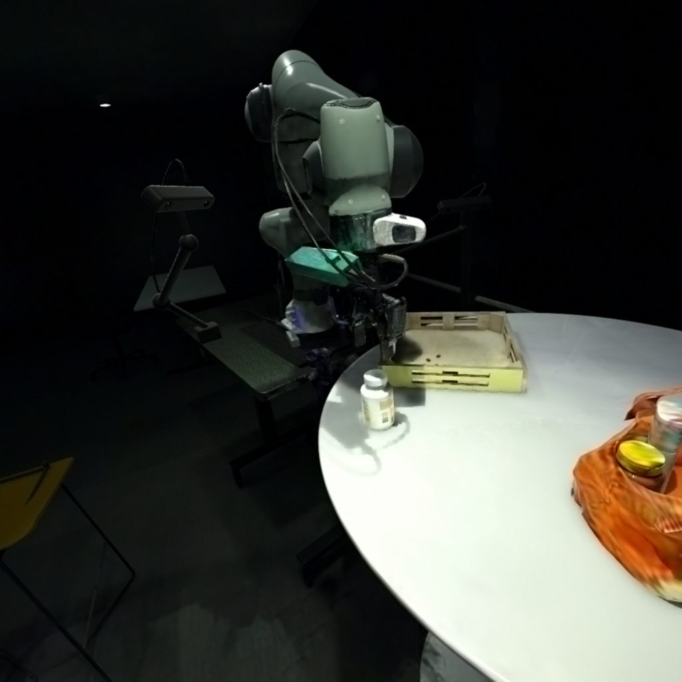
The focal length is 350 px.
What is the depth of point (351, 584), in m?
1.434
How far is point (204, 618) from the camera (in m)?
1.379
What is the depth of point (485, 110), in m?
1.391
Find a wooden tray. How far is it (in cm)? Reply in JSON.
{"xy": [499, 349], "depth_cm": 83.3}
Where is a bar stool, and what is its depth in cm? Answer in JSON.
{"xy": [16, 489], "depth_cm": 115.2}
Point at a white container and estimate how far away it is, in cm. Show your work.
Pixel: (380, 397)
Endpoints: (362, 407), (393, 405)
Apparent size = √((393 - 362)² + (407 - 405)²) = 31 px
True size ≈ 5.4 cm
Distance from the camera = focal length × true size / apparent size = 350 × 5.4 / 31 = 61.0 cm
